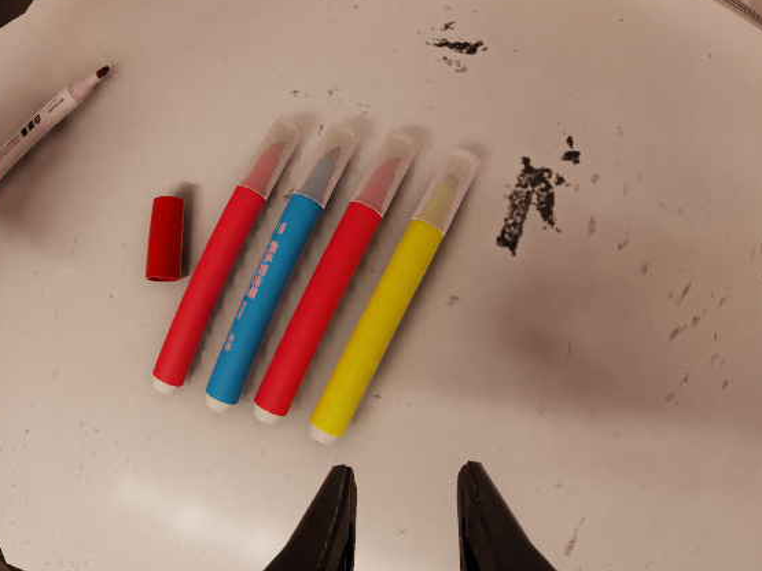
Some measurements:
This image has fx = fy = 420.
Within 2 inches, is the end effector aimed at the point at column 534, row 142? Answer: No.
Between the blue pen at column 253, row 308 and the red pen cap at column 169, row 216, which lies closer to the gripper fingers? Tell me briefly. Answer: That's the blue pen.
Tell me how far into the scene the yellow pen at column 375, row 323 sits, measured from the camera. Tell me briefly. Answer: The yellow pen at column 375, row 323 sits about 6.4 inches away.
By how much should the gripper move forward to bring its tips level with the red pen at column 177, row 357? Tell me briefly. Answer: Something like 2.7 inches.
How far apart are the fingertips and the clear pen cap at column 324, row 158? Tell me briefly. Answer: Approximately 5.1 inches.
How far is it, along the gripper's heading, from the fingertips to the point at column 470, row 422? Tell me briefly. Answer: The point at column 470, row 422: 2.5 inches.
